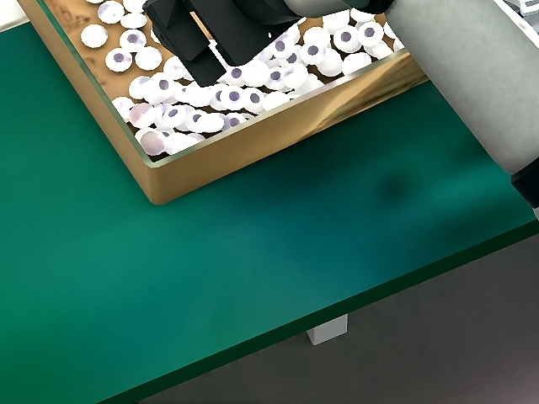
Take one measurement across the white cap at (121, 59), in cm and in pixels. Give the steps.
Real size ≈ 1.9 cm
Edges: (105, 59), (132, 59)
Size in pixels = 132 - 105 = 27 px
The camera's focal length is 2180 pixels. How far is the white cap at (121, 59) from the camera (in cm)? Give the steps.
Distance from the camera = focal length × real size / size in pixels = 2180 × 1.9 / 27 = 153.4 cm
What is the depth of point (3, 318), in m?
1.484
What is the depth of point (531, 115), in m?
1.204
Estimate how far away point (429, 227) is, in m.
1.505
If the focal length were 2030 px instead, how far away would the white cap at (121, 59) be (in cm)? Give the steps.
Distance from the camera = focal length × real size / size in pixels = 2030 × 1.9 / 27 = 142.9 cm
